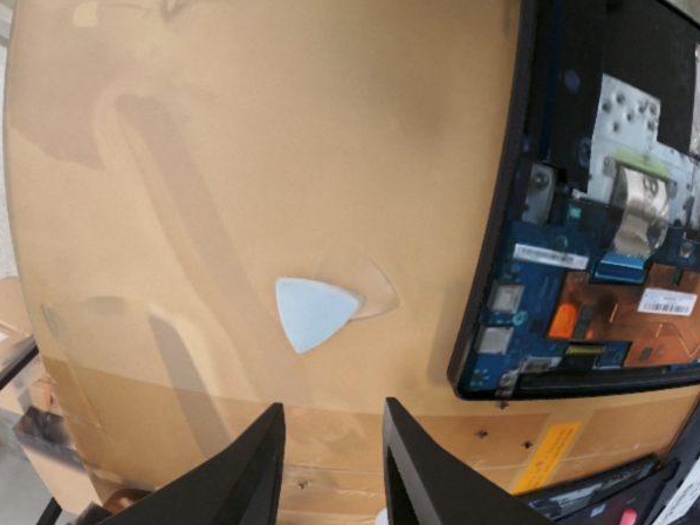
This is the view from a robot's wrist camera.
Q: The open black laptop at (623,218) left of the gripper? Return a boolean.
A: false
Q: From where the fingers are now, what move reaches the light blue triangular pick at (301,302)? Give all three directions. Report lengths in centimeters. Roughly is fine. Leave out the unit. Positive means right and down and forward.
A: -2, -1, 6
Q: If I wanted my jaws lined up with pixel (676,34), how far would I slide sideways in centimeters? Roughly is fine. Leave out the unit. Count right as positive.
A: 16
Q: How far is the open black laptop at (623,218) in front of your fingers, counting only the direction they point in centimeters? Roughly is fine. Leave out the unit.
A: 4
Q: What's the offset between my fingertips and pixel (327,286), per axis of my own frame in centimeters? Roughly is fine. Leave out the unit. Count right and down and forward as positive.
A: 0, -2, 6
Q: How far must I push the gripper forward so the fingertips line up with pixel (676,34) in centimeters? Roughly is fine. Leave out the unit.
A: 5
